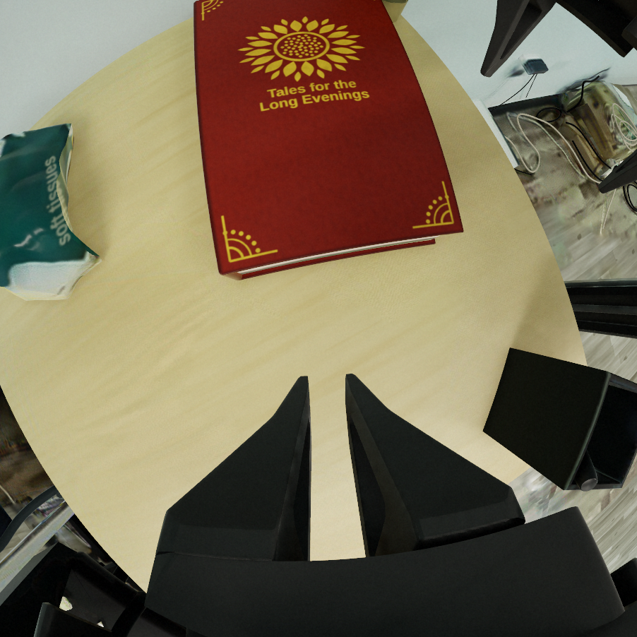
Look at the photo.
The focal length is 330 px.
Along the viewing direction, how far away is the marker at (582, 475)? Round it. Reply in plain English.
The camera depth at the marker at (582, 475) is 15cm.
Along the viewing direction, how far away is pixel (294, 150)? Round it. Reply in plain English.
The camera depth at pixel (294, 150) is 20cm.
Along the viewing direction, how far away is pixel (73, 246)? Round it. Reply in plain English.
The camera depth at pixel (73, 246) is 21cm.
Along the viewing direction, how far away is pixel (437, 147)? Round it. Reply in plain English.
The camera depth at pixel (437, 147) is 21cm.
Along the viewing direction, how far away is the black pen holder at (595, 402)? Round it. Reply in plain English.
The camera depth at the black pen holder at (595, 402) is 16cm.
